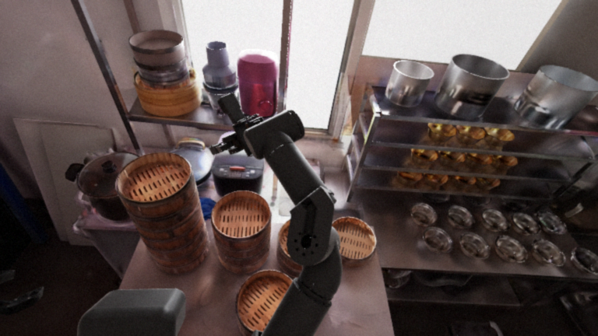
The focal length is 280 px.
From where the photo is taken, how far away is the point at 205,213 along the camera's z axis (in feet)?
4.62

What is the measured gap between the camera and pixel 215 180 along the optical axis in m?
1.40

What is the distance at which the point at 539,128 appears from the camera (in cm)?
131.8

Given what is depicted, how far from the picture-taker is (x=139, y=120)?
4.077 feet

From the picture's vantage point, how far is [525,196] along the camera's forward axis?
163.6 cm

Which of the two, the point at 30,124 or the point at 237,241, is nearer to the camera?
the point at 237,241

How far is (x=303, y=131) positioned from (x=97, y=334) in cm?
51.2

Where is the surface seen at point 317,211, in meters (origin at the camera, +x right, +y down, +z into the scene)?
(0.032, 0.076, 0.496)

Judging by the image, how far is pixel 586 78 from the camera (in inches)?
50.56

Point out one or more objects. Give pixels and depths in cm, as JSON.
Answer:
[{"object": "steel shelf rack", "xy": [383, 131], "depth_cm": 142.9}, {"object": "grey kitchen appliance", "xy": [214, 79], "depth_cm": 115.0}, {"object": "basket", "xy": [177, 203], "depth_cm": 82.0}]

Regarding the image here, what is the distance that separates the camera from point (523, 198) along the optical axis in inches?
64.68

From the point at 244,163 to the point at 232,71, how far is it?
1.464ft

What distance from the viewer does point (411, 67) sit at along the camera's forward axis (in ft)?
4.45

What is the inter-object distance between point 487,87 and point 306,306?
1191 mm

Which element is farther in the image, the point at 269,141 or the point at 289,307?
the point at 269,141

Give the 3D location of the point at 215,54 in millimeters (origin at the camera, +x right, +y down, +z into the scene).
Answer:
(-327, -446, 1103)

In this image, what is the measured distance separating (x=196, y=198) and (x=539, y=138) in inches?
69.10

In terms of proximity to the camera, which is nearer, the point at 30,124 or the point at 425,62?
the point at 425,62
